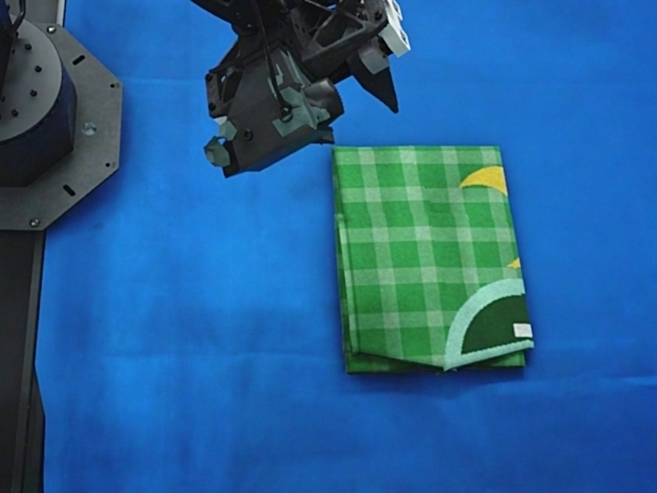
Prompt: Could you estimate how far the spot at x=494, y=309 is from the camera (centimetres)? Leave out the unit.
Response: 81.2

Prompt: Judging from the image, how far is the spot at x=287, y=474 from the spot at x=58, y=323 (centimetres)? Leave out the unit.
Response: 22.9

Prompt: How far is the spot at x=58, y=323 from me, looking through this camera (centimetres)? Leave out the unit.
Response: 75.0

